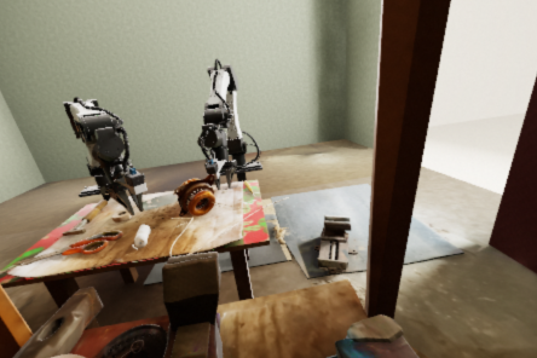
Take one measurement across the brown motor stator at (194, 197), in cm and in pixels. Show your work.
Actual size ≈ 10.4 cm
Edges: (177, 201), (214, 193)
Size in the image = sqrt((214 - 177)^2 + (201 - 193)^2) = 38 px
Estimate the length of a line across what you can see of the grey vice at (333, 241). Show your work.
Actual size ≈ 23.4 cm
Edges: (328, 215), (340, 269)
Size in the image = sqrt((340 - 328)^2 + (269 - 215)^2) = 55 px
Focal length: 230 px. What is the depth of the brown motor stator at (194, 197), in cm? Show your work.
Distance = focal length * actual size / size in the image = 230 * 10.4 / 38 = 62.9 cm
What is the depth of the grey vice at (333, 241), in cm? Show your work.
Distance = focal length * actual size / size in the image = 230 * 23.4 / 55 = 97.9 cm
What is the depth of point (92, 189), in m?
1.040
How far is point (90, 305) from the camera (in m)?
0.484
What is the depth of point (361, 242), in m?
0.981
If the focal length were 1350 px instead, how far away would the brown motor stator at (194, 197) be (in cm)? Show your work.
Distance = focal length * actual size / size in the image = 1350 * 10.4 / 38 = 369.5 cm
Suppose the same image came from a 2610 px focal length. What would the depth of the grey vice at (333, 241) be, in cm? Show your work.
Distance = focal length * actual size / size in the image = 2610 * 23.4 / 55 = 1110.4 cm
